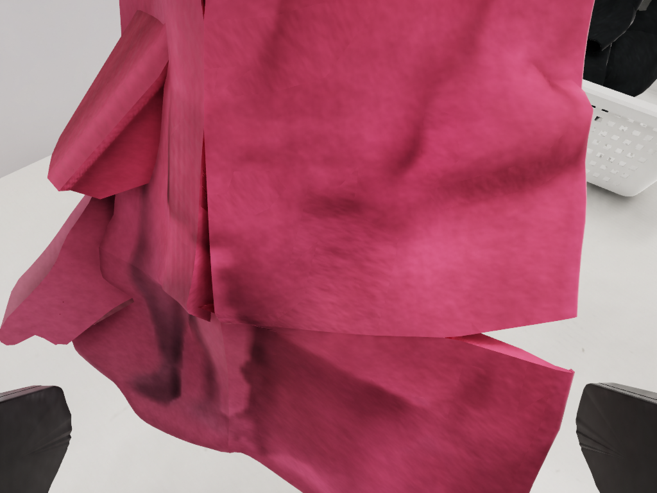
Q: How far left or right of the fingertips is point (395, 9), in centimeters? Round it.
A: right 1 cm
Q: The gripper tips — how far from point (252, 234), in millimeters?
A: approx. 31 mm
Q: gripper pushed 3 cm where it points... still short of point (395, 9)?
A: no
